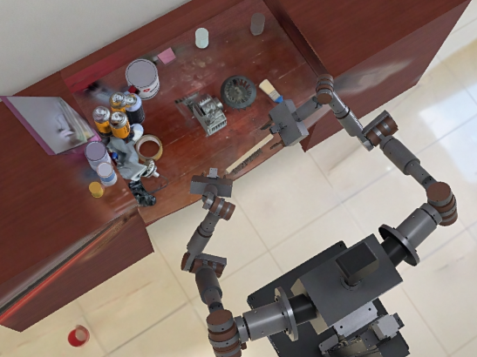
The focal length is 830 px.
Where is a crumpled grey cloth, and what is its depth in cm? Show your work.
Pixel: (131, 165)
Edges: (117, 137), (138, 180)
Apparent size = √((138 − 117)² + (180 − 137)²) = 48 px
Real size ≈ 18.1 cm
Distance from the camera = focal length × real size ÷ apparent size = 830 × 18.1 ÷ 48 = 313.0 cm
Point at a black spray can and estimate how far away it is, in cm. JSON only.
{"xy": [135, 103], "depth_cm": 294.3}
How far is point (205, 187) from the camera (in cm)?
284.5
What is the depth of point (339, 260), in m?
2.439
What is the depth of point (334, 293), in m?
2.616
